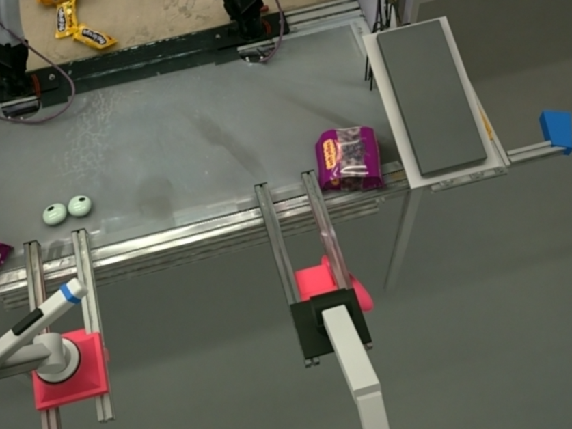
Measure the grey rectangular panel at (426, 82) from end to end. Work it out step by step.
Real size: about 28.9 cm
Opposite edges: (408, 26), (454, 168)
Apparent size = sqrt((454 - 408)^2 + (168 - 26)^2) = 149 px
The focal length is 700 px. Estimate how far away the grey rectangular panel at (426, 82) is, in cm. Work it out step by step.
Distance from the camera = focal length * real size / apparent size = 700 * 28.9 / 149 = 135.8 cm
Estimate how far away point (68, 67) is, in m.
1.823
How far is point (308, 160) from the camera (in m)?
1.652
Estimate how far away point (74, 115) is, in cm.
174.9
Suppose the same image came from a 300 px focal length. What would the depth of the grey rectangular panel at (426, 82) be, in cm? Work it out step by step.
Distance from the camera = focal length * real size / apparent size = 300 * 28.9 / 149 = 58.2 cm
